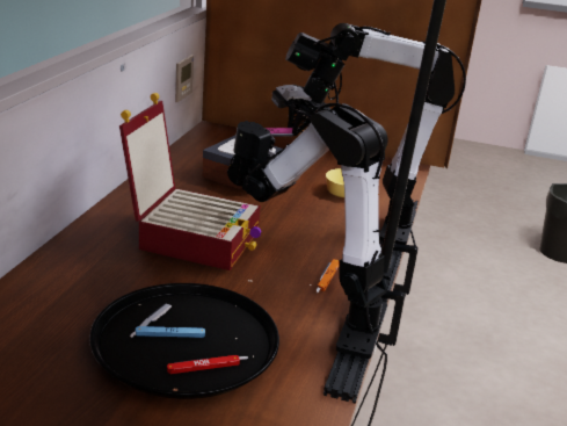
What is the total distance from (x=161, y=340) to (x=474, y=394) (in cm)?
148.6

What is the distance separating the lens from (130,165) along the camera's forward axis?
1.668 metres

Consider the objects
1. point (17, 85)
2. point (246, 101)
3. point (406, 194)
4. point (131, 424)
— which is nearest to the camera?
point (131, 424)

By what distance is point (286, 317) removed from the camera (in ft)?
5.095

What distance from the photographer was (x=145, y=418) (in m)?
1.241

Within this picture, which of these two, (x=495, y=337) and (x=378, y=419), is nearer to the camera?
(x=378, y=419)

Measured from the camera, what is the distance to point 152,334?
4.720 feet

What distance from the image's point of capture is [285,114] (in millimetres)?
2497

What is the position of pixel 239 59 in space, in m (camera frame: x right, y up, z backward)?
(-0.147, 0.509, -2.475)

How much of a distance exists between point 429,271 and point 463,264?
191 millimetres

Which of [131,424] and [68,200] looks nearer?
[131,424]

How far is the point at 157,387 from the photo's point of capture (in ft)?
4.292

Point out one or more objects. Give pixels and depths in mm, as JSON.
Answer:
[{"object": "fri razor", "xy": [155, 331], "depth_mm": 1438}, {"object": "black tray", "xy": [256, 327], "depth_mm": 1500}, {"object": "mon razor", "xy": [200, 365], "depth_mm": 1358}, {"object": "case", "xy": [225, 222], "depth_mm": 1753}]

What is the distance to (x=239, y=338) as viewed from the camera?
1463 mm

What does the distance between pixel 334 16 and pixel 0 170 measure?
120.7 cm

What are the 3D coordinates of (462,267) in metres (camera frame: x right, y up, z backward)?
(0.801, -0.245, -3.363)

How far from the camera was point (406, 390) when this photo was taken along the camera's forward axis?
2542 millimetres

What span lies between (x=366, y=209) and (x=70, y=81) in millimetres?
782
